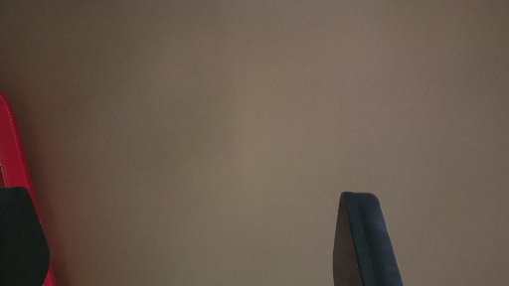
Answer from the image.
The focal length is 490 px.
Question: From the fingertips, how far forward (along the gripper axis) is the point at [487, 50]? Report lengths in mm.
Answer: 204mm

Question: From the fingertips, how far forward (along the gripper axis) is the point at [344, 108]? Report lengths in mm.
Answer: 182mm

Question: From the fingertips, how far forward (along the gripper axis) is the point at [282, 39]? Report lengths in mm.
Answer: 212mm

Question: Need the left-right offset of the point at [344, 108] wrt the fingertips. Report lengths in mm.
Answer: 67mm to the right

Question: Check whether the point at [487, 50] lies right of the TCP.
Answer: yes

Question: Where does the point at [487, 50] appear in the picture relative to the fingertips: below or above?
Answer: above

